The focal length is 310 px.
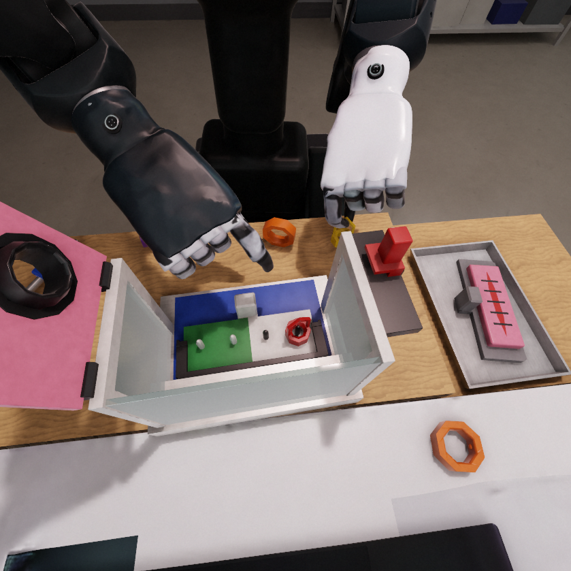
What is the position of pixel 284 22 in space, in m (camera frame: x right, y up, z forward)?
(-0.001, 0.371, 0.419)

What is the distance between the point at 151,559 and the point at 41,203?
1.634 metres

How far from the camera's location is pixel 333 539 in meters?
0.276

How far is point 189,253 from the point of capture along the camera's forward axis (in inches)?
9.17

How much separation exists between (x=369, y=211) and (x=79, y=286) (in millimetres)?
262

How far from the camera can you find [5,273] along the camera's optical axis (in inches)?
6.09

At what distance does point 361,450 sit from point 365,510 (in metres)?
0.046

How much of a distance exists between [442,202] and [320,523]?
1.502 metres

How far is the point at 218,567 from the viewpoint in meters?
0.254

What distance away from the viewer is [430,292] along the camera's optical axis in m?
0.408

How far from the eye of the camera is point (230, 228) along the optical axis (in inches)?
9.42

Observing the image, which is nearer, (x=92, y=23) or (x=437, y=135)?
(x=92, y=23)

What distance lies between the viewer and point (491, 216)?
1426 mm

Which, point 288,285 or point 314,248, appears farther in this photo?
point 314,248

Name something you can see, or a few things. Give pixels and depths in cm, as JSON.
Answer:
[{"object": "pegboard", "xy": [240, 342], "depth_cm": 33.3}, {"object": "red ring", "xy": [303, 320], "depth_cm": 30.4}, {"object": "metal tray", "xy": [428, 266], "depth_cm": 44.3}]

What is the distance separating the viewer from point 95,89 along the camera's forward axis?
8.44 inches

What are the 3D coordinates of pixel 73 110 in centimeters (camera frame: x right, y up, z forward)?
(-15.3, 12.7, 21.6)

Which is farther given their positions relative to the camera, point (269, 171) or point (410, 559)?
point (269, 171)
